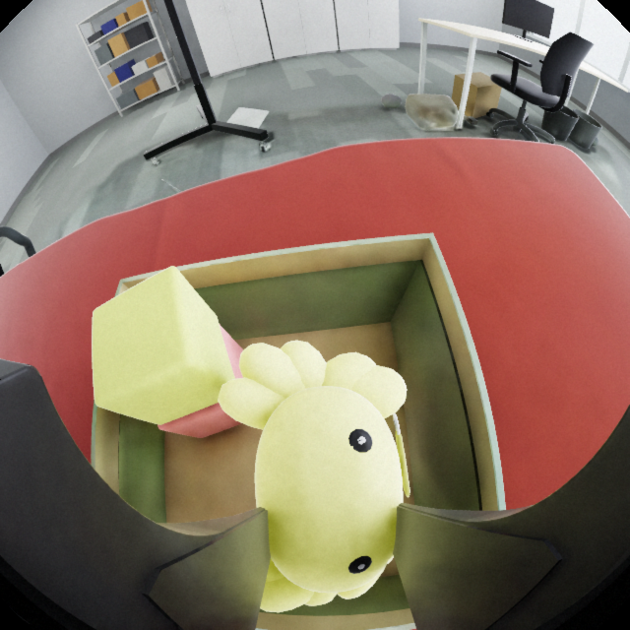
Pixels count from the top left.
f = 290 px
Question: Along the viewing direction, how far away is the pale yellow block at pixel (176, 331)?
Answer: I'd estimate 11.9 cm.

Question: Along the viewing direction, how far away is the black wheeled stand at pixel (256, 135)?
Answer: I'd estimate 159.9 cm.

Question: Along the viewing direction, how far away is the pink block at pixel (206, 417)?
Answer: I'd estimate 16.9 cm.

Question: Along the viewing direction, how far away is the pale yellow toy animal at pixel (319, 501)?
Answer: I'd estimate 8.0 cm.

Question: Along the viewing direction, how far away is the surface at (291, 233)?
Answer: I'd estimate 30.6 cm.

